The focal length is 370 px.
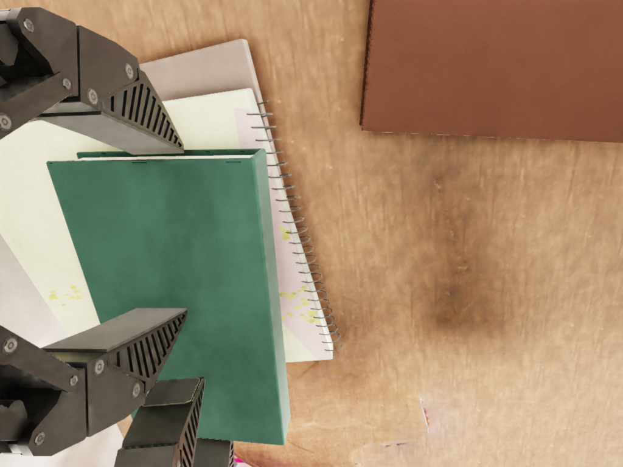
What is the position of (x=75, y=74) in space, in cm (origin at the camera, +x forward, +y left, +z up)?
(11.4, 7.2, 4.9)

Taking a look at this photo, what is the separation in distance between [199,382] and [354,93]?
0.19m

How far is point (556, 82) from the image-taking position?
0.663 feet

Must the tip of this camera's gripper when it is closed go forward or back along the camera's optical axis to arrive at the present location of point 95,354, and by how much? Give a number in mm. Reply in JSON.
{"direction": "back", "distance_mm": 78}

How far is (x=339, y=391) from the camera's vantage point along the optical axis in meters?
0.34

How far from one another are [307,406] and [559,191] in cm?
27.4

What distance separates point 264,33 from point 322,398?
0.984 ft

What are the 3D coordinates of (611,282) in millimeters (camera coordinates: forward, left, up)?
(277, -223, -36)

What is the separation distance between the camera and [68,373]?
108 millimetres

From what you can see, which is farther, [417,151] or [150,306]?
[417,151]

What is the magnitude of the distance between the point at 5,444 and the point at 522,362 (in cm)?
33.9

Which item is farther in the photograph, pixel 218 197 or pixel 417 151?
pixel 417 151

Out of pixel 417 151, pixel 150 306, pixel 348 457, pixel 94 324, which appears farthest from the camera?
pixel 348 457

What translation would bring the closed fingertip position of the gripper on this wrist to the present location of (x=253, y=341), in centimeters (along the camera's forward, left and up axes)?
(1.4, -4.3, -6.4)

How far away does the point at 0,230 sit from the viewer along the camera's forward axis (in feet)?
0.84

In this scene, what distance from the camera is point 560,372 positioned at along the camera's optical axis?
31.5cm

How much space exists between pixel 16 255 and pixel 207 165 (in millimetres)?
188

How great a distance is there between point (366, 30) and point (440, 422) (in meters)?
0.33

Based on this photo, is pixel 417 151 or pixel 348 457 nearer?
pixel 417 151

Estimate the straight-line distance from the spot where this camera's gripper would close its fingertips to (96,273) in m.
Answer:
0.05

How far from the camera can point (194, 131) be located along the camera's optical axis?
0.721 feet

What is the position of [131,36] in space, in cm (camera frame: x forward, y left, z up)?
(22.9, 11.1, 12.1)

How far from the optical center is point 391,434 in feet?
1.17

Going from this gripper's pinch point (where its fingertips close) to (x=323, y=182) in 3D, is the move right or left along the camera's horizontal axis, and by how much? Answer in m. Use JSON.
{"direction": "right", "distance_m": 0.086}

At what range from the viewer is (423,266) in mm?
282

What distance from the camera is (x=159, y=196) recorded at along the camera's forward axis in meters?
0.19

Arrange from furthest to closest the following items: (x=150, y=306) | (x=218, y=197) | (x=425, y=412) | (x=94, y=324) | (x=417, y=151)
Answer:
(x=425, y=412), (x=94, y=324), (x=417, y=151), (x=150, y=306), (x=218, y=197)
